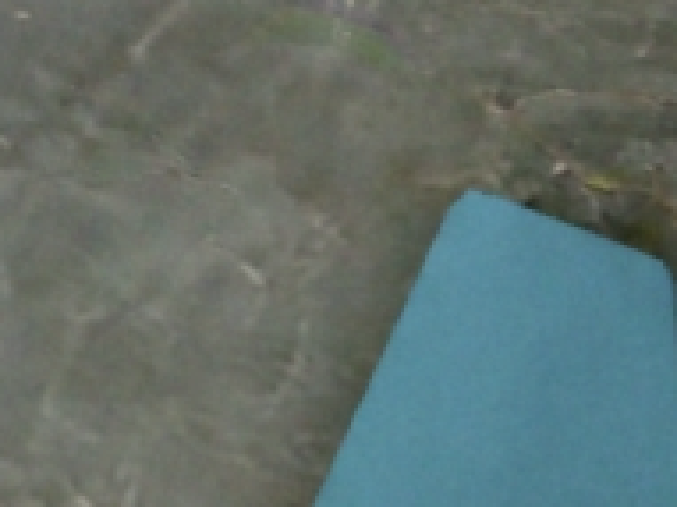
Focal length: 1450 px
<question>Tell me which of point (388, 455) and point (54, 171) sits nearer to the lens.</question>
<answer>point (388, 455)</answer>
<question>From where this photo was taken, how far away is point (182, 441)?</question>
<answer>228 mm</answer>
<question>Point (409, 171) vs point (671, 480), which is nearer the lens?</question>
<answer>point (671, 480)</answer>
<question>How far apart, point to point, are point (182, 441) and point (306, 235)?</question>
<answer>39 mm</answer>
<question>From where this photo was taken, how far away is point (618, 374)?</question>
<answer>209 mm</answer>
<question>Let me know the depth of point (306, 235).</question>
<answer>242 mm</answer>
